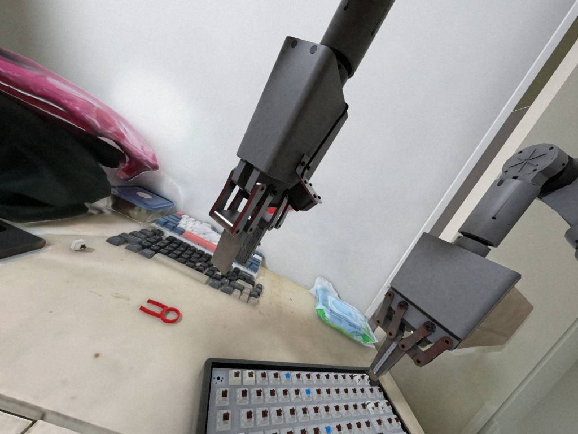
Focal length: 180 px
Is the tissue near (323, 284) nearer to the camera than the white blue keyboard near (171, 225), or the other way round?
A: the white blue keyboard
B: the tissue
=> A
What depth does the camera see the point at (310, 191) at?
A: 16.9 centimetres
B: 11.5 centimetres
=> A
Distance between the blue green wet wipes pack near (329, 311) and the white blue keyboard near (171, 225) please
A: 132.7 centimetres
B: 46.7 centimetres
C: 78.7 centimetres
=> B
